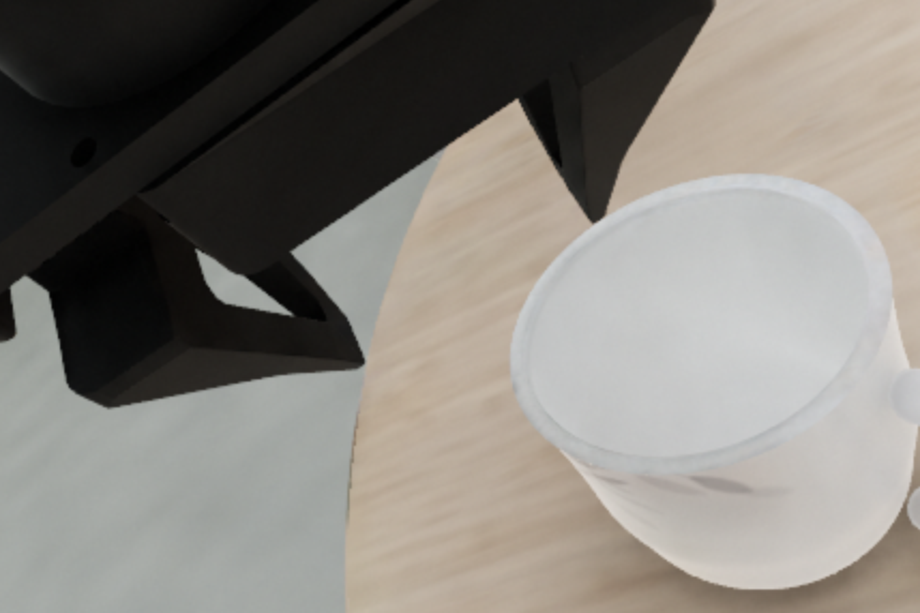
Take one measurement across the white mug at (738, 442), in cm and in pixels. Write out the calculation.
Real size ≈ 8.5 cm
Opposite edges: (636, 537), (893, 300)
Size in pixels = √((893 − 636)² + (537 − 300)²) = 350 px
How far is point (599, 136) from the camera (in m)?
0.129
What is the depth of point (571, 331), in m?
0.252
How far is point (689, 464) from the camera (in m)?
0.187
